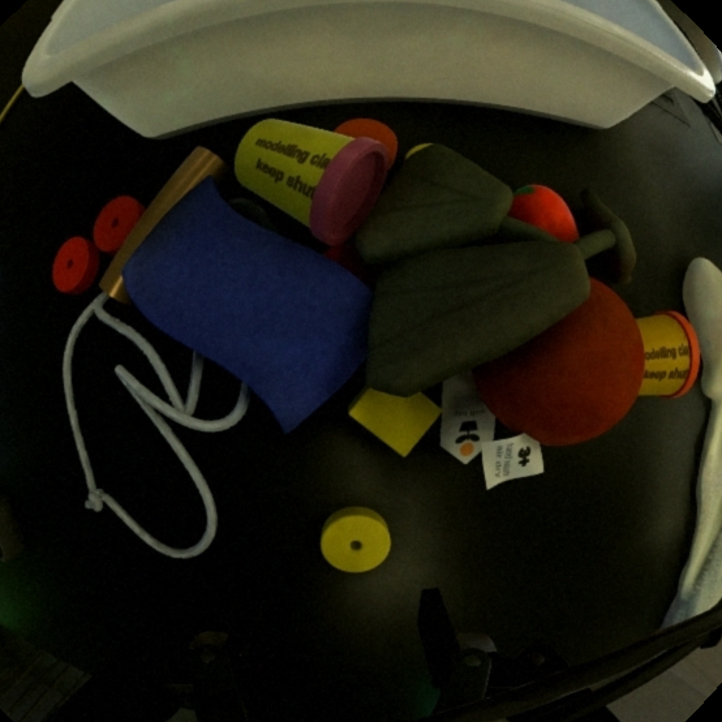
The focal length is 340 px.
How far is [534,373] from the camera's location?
0.323 feet

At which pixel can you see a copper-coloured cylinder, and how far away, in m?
[187,180], 0.132 m

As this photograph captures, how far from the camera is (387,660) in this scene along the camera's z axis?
157 millimetres

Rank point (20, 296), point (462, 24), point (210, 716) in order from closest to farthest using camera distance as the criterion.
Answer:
point (210, 716)
point (462, 24)
point (20, 296)

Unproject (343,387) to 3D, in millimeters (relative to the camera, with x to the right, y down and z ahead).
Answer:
(-8, 12, 156)

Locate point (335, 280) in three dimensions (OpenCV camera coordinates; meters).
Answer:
(-0.010, -0.033, 0.135)

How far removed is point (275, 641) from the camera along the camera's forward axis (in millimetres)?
154

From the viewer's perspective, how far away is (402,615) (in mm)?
157

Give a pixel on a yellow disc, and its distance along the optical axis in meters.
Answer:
[352, 536], 0.144 meters

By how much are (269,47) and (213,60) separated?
2.5 centimetres

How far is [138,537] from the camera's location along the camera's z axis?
15.1 cm

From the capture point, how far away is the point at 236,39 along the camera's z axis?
0.276 feet

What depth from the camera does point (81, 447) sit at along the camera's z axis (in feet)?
0.473

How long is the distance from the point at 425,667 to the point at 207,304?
0.848ft

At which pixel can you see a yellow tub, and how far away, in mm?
(284, 172), 114 mm

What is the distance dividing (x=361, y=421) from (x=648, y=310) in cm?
20.0

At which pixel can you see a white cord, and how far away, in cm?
(162, 372), 14.3 cm

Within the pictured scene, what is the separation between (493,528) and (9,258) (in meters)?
0.379

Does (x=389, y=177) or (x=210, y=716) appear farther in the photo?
(x=389, y=177)

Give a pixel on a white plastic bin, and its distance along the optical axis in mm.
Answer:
(249, 31), 81 mm

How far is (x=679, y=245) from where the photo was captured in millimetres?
166

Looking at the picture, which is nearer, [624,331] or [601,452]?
[624,331]
